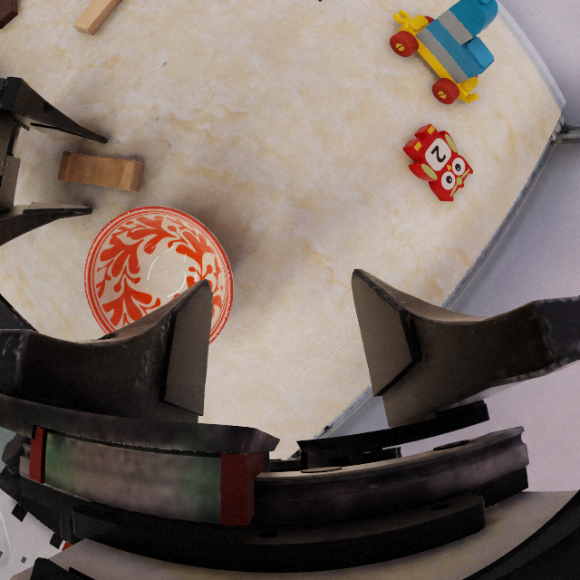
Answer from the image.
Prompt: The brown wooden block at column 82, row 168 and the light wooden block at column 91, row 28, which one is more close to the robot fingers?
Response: The brown wooden block.

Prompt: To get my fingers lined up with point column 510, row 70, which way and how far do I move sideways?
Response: Right 12.4 in.

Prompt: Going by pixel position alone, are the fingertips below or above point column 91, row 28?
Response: Below.

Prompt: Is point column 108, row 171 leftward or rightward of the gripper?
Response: Left.

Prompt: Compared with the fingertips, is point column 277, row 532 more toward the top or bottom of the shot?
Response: Bottom.

